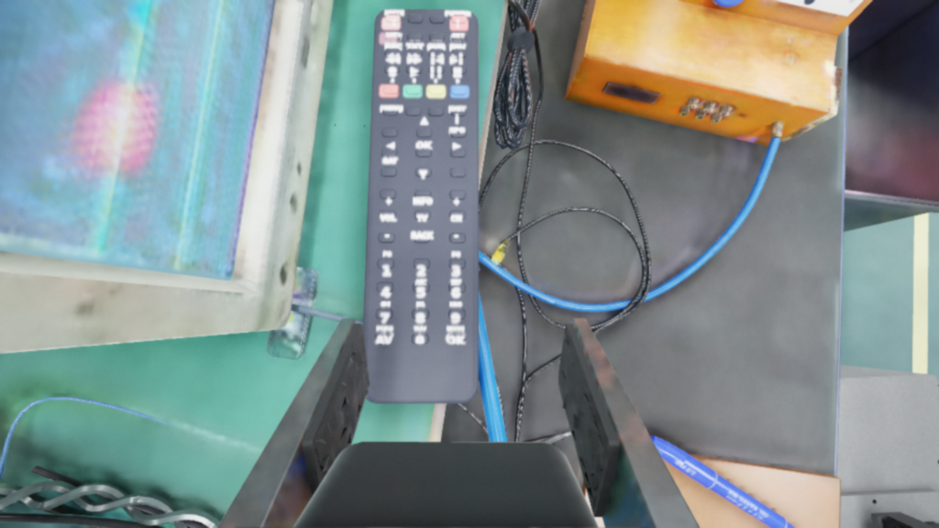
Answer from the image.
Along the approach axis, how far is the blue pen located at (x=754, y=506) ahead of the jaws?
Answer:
11.2 centimeters
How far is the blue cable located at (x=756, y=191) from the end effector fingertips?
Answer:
35.3 centimeters
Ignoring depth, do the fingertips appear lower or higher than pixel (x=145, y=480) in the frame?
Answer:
higher
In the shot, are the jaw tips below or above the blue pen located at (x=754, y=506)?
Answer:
above
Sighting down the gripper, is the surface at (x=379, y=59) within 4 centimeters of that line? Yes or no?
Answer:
no
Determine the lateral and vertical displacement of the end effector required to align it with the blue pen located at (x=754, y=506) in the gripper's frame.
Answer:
22.9 centimeters to the right; 24.0 centimeters down
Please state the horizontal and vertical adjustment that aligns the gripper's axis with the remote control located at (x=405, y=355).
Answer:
2.4 centimeters to the left; 2.7 centimeters down
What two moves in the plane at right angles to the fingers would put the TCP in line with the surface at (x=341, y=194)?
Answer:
5.8 centimeters to the left; 2.4 centimeters up
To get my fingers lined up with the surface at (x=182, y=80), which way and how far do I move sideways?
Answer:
7.4 centimeters to the left
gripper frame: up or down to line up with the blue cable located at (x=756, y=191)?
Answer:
down
